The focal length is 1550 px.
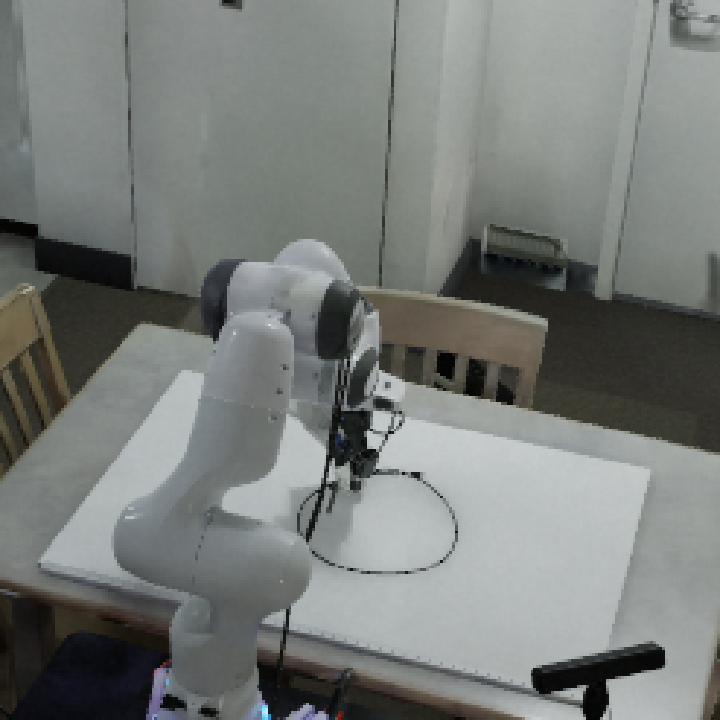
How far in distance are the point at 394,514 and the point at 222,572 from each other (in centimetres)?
74.3

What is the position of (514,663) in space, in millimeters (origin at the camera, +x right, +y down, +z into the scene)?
(231, 453, 2308)

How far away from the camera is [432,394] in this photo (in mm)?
2899

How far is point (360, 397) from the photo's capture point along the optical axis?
2369mm

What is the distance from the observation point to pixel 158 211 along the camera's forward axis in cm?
443.2

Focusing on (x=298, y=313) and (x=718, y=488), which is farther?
(x=718, y=488)

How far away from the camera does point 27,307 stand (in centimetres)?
288.9

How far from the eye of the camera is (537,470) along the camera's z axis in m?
2.709

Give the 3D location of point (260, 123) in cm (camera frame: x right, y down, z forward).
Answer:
(-26.5, -63.4, 417.5)

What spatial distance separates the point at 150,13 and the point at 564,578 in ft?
7.363

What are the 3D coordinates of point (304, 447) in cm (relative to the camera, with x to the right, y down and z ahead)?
(-9.7, 15.4, 273.8)

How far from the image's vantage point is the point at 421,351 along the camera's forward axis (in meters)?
4.378

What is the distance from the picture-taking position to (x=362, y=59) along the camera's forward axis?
3.980m

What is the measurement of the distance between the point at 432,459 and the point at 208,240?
6.121 ft

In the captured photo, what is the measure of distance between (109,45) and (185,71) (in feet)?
0.724

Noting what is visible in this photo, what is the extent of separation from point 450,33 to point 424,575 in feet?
6.152

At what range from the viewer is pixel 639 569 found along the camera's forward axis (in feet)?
8.233

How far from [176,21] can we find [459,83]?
763 mm

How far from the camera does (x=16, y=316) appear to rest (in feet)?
9.387
